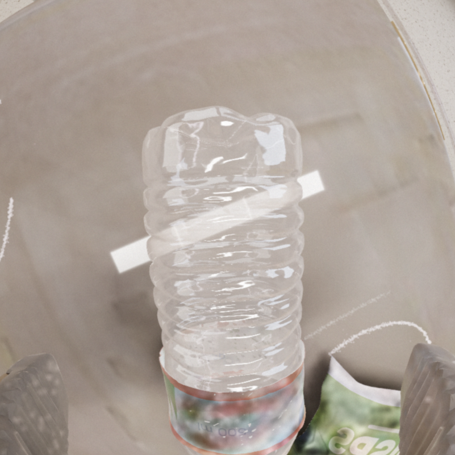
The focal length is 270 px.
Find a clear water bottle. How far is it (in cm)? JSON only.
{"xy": [227, 204], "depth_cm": 7.7}
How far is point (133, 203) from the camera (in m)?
0.13
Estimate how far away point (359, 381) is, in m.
0.17
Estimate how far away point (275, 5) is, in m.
0.14
